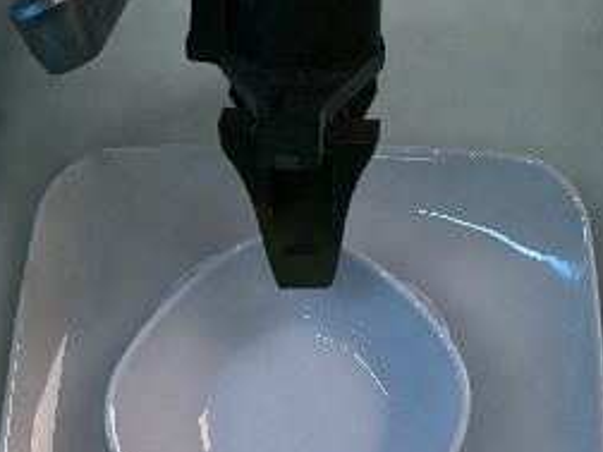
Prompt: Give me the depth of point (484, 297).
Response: 52.8 centimetres.

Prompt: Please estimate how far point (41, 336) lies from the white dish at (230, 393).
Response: 8.1 centimetres.

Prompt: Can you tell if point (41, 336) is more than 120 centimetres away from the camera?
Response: Nope.

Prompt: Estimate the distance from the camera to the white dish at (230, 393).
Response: 51.7 centimetres.

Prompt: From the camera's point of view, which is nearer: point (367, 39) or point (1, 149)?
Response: Point (367, 39).

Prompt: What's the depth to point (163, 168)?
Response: 54.7 centimetres.

